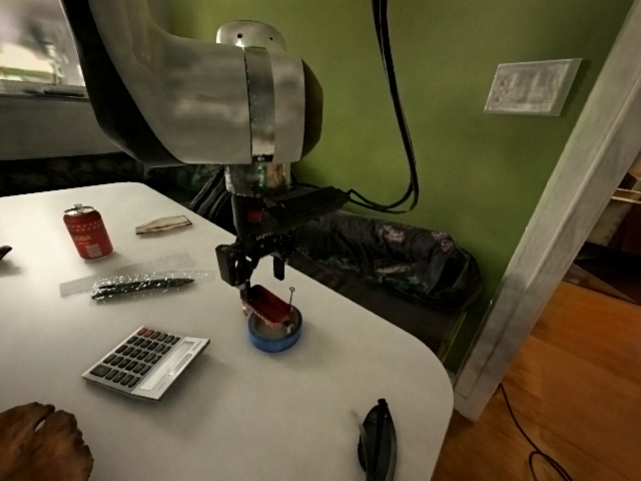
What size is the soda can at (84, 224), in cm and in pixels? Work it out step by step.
True size ≈ 13.6 cm
Edge pixels: (75, 204), (100, 258)
Apparent size = √((100 − 75)² + (258 − 204)²) = 60 px
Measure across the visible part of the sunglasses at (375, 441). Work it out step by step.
True size ≈ 4.7 cm
Edge pixels: (357, 444), (396, 438)
Apparent size = √((396 − 357)² + (444 − 438)²) = 39 px
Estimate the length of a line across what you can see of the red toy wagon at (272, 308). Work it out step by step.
True size ≈ 9.3 cm
Edge pixels: (242, 307), (292, 310)
Apparent size = √((292 − 242)² + (310 − 307)²) = 50 px
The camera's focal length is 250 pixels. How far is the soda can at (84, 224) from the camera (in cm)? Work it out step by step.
Depth = focal length × true size / apparent size = 250 × 13.6 / 60 = 56.7 cm
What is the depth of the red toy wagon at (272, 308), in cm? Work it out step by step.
Depth = focal length × true size / apparent size = 250 × 9.3 / 50 = 46.5 cm
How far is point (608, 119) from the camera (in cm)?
56.7
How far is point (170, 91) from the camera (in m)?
0.171
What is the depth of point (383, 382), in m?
0.374
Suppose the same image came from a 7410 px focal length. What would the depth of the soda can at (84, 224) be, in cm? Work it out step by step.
Depth = focal length × true size / apparent size = 7410 × 13.6 / 60 = 1679.6 cm
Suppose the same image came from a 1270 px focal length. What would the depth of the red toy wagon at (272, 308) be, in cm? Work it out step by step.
Depth = focal length × true size / apparent size = 1270 × 9.3 / 50 = 236.2 cm
